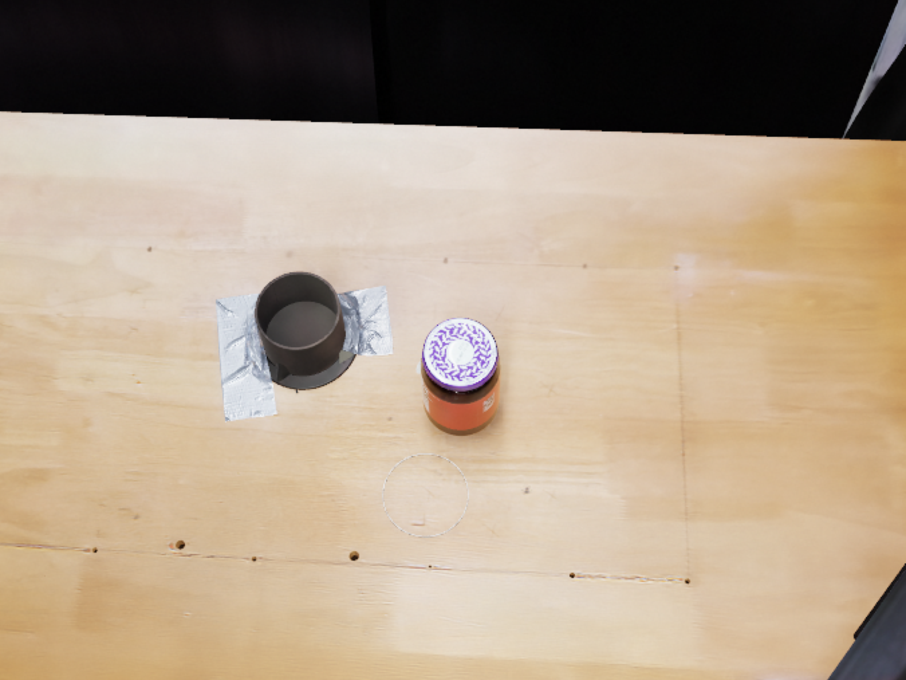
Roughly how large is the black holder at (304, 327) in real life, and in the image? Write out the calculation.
True size ≈ 11.4 cm
Edges: (285, 273), (320, 387)
Size in the image = √((320 − 285)² + (387 − 273)²) = 119 px
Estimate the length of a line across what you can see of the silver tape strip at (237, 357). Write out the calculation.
True size ≈ 4.5 cm
Edges: (219, 359), (265, 354)
Size in the image = √((265 − 219)² + (359 − 354)²) = 46 px
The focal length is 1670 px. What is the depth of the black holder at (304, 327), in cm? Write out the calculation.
Distance from the camera = focal length × true size ÷ size in the image = 1670 × 11.4 ÷ 119 = 160.0 cm
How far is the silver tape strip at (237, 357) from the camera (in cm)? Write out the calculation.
Distance from the camera = focal length × true size ÷ size in the image = 1670 × 4.5 ÷ 46 = 163.4 cm
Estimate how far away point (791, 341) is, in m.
1.58
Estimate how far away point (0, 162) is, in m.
1.70
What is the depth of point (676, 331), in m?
1.58
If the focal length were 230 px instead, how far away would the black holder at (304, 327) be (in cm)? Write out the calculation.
Distance from the camera = focal length × true size ÷ size in the image = 230 × 11.4 ÷ 119 = 22.0 cm
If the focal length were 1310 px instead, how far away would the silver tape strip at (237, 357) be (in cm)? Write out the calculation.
Distance from the camera = focal length × true size ÷ size in the image = 1310 × 4.5 ÷ 46 = 128.2 cm
